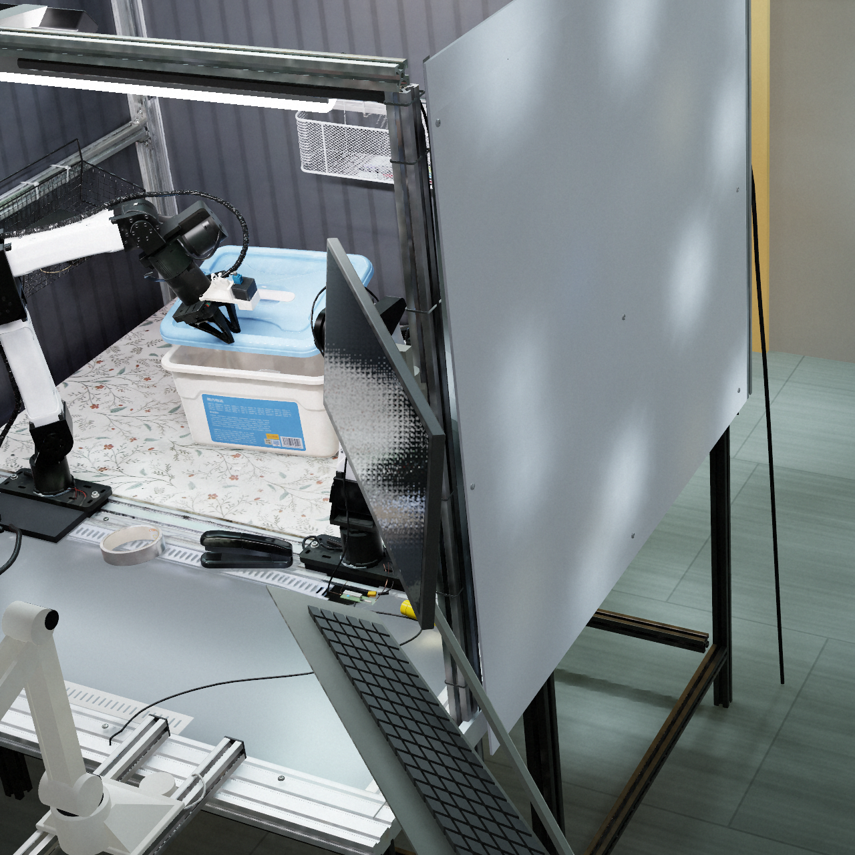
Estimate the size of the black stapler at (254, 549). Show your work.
Real size ≈ 14.1 cm
Edges: (205, 549), (292, 549)
Size in pixels = 292 − 205 = 87 px
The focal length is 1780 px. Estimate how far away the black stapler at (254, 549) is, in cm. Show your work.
Depth = focal length × real size / size in pixels = 1780 × 14.1 / 87 = 288.5 cm
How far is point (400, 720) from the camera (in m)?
1.912
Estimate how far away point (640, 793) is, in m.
3.169
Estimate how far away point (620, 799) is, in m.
3.151
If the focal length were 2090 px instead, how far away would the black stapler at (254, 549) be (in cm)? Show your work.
Depth = focal length × real size / size in pixels = 2090 × 14.1 / 87 = 338.7 cm
